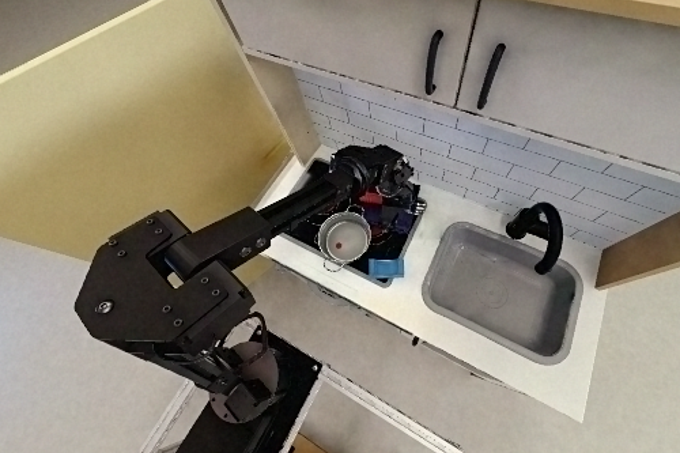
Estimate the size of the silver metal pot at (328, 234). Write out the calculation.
Actual size ≈ 10.0 cm
Opposite edges: (321, 251), (368, 225)
Size in the image = √((368 − 321)² + (251 − 225)²) = 54 px
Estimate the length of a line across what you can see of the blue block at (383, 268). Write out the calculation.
Actual size ≈ 6.1 cm
Opposite edges: (368, 268), (403, 268)
Size in the image = 403 − 368 = 35 px
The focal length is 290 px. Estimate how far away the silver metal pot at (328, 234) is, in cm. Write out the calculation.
Distance = focal length × actual size ÷ size in the image = 290 × 10.0 ÷ 54 = 53.7 cm
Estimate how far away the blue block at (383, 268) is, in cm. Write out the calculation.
Distance = focal length × actual size ÷ size in the image = 290 × 6.1 ÷ 35 = 50.5 cm
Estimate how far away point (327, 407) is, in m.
1.035
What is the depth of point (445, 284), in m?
0.581
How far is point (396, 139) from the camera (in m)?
0.531
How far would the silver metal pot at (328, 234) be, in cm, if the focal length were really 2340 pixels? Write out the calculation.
Distance = focal length × actual size ÷ size in the image = 2340 × 10.0 ÷ 54 = 433.3 cm
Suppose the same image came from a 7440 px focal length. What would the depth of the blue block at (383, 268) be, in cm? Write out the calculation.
Distance = focal length × actual size ÷ size in the image = 7440 × 6.1 ÷ 35 = 1296.7 cm
